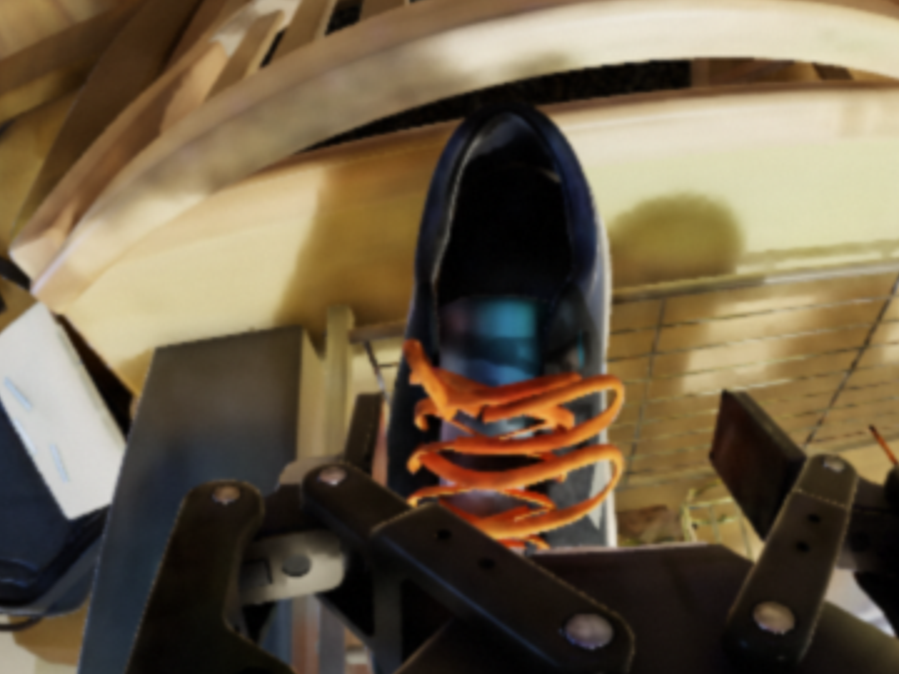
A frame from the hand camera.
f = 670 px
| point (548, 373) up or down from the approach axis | down |
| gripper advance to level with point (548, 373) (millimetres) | 57 |
